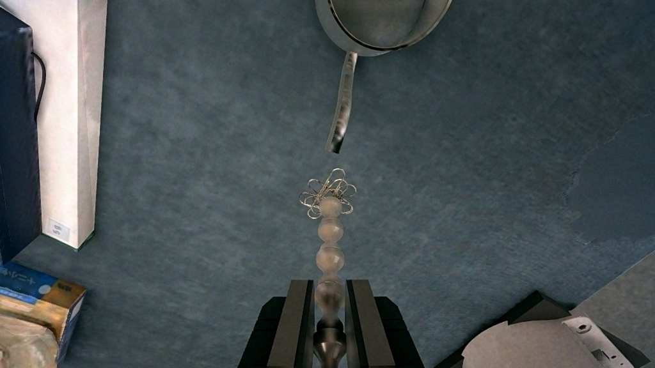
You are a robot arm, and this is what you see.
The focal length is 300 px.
- Estimate the real-world distance between the beaded rod at pixel 330,335 and the point at 350,69.
- 16.7 centimeters
- Could you work out the distance between the point at 615,127 and the metal gooseneck pitcher at pixel 394,27?
- 20.8 centimeters
- Tell me which of the metal gooseneck pitcher at pixel 394,27 and the beaded rod at pixel 330,335 sits nearer to the lens.
- the beaded rod
- Guess how far the point at 84,207 is from the lens.
- 27.1 centimeters
- Calculate the distance from the point at 606,278 to the point at 84,207.
- 53.9 centimeters
